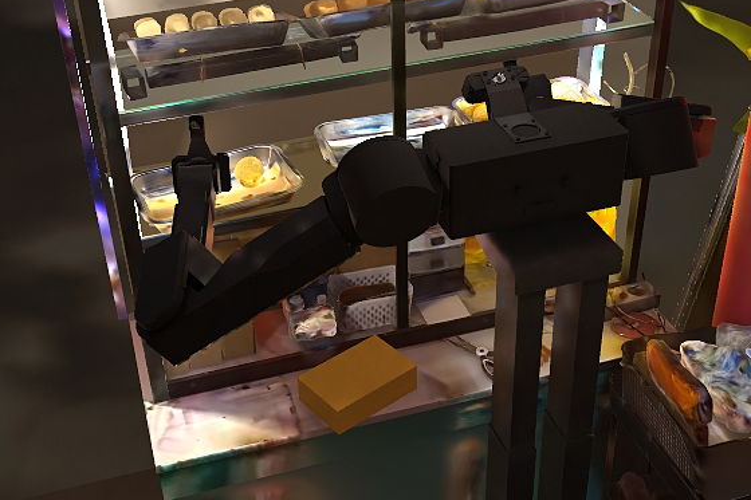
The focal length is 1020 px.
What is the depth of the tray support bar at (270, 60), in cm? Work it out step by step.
Actual span ≈ 39.0 cm
Opposite edges: (146, 79), (357, 47)
Span in the image = √((357 - 146)² + (79 - 47)²) = 213 px
Distance from the camera = focal length × actual span / span in the image = 1020 × 39.0 / 213 = 186.8 cm
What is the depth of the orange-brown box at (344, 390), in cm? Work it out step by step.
Actual span ≈ 20.8 cm
Opposite edges: (310, 410), (403, 356)
Span in the image = √((403 - 310)² + (410 - 356)²) = 108 px
Distance from the camera = focal length × actual span / span in the image = 1020 × 20.8 / 108 = 196.4 cm
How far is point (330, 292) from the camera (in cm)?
207.3
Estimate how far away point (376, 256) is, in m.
2.154
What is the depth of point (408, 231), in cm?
140.3
